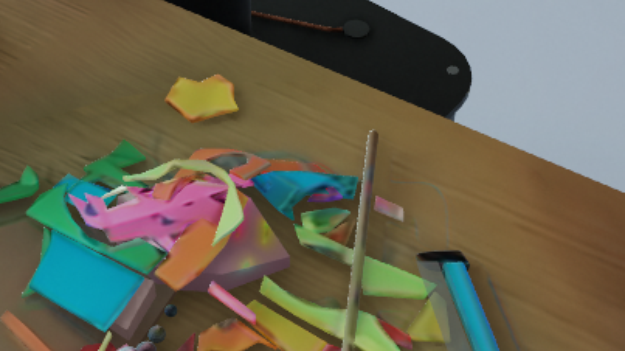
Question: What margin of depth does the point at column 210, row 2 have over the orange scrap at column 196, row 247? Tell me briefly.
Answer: Around 41.9 cm deeper.

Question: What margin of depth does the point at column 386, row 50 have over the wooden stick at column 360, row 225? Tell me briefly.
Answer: Around 57.5 cm deeper.

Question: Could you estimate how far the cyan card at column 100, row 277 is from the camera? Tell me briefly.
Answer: 48.9 cm or so.

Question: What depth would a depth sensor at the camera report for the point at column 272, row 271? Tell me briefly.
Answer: Roughly 50.8 cm.

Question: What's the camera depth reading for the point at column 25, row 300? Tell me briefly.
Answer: 48.9 cm, roughly.

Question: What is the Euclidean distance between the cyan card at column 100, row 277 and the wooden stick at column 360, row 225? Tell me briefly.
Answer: I get 12.4 cm.

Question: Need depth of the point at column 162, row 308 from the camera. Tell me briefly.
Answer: About 49.0 cm.

